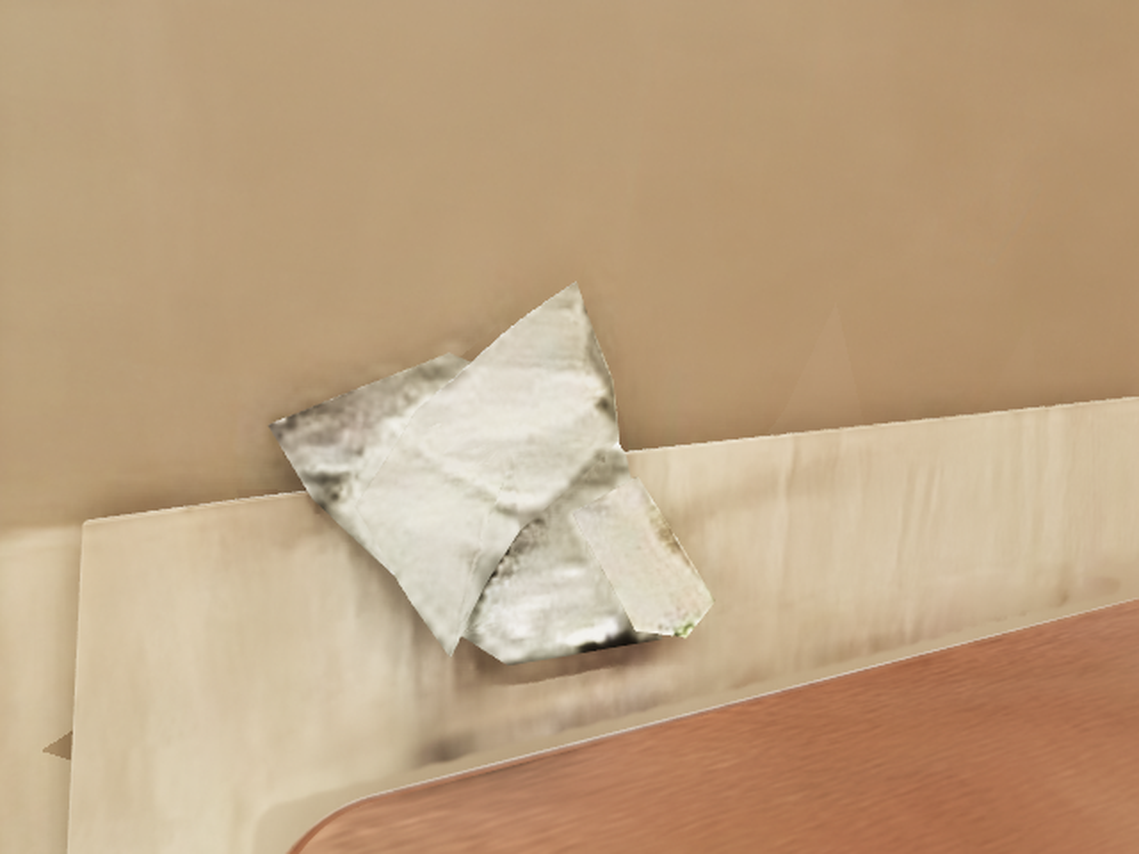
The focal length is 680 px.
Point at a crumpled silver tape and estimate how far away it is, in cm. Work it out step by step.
Pixel: (497, 433)
Endpoints: (426, 363), (562, 656)
Span in the image = √((562 − 426)² + (656 − 363)²) = 323 px
Physical span ≈ 5.0 cm
Distance = focal length × physical span ÷ span in the image = 680 × 5.0 ÷ 323 = 10.5 cm
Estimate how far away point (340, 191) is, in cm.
9.5
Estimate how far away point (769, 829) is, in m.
0.077
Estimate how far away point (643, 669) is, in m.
0.117
